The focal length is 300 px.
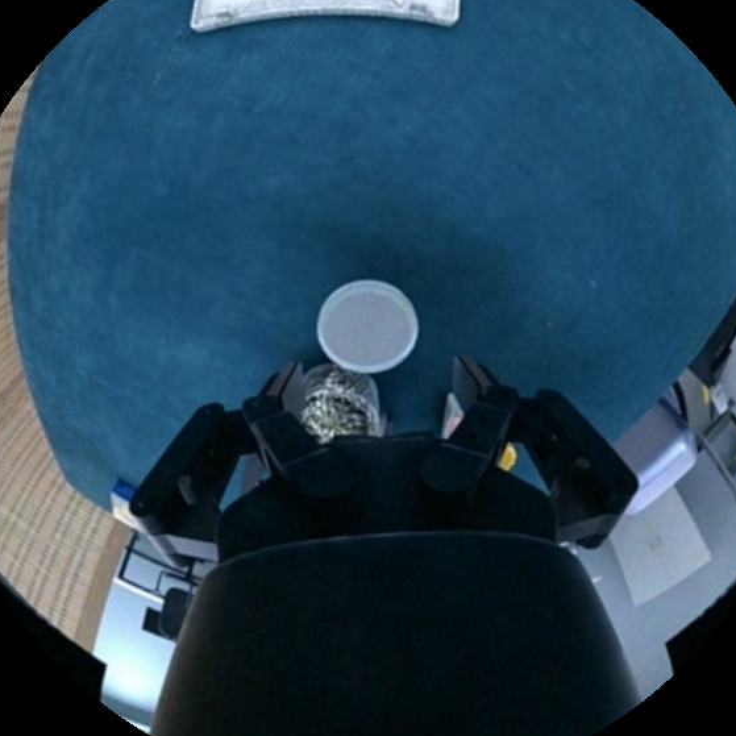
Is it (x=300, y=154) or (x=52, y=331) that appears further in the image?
(x=52, y=331)

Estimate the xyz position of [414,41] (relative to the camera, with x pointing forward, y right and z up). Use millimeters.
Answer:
(88, 23, 164)

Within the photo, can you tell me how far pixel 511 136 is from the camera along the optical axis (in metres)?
0.117

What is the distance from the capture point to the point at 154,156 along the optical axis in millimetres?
116

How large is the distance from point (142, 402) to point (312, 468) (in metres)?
0.259

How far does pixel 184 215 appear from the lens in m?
0.141

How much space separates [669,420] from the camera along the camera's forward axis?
31.9 cm

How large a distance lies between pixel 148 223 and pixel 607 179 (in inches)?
11.59

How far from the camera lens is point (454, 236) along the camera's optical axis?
0.507 feet

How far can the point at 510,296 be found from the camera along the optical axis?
0.176 m

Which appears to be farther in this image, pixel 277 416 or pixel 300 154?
pixel 300 154

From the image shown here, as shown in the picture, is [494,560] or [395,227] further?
[395,227]

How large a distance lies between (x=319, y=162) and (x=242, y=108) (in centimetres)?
5.5

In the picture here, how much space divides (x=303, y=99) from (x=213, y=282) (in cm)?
12.0

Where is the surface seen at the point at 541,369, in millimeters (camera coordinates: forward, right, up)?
(211, 136, -2)

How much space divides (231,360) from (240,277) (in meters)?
0.065

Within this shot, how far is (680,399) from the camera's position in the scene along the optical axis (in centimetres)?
32.0

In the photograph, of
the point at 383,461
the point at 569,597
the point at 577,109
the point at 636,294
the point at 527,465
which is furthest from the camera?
the point at 527,465

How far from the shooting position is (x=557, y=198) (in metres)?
0.136

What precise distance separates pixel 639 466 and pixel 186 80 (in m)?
0.687

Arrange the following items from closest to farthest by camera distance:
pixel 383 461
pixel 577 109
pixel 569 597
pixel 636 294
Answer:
pixel 569 597
pixel 383 461
pixel 577 109
pixel 636 294

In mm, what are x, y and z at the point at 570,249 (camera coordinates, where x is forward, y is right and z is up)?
(155, 131, 75)

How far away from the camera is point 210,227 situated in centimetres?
14.7
